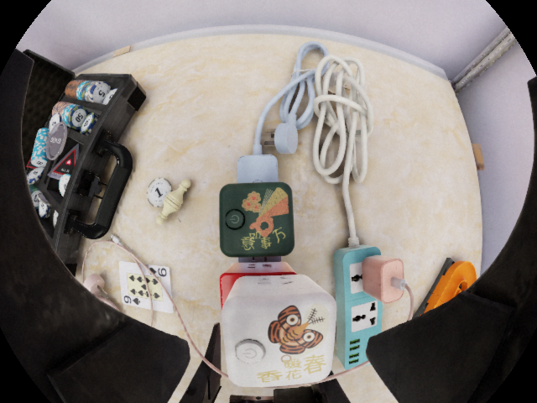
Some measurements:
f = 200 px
the small cream figurine at (174, 204)–the dark green cube at (261, 223) distance	4.9 inches
the dark green cube at (261, 223) width, estimated	2.2 inches
the coiled blue cable at (285, 138) or the white cube socket at (279, 348) farther away	The coiled blue cable
farther from lens, the dark green cube at (261, 223) or the bundled white cord at (334, 80)	The bundled white cord
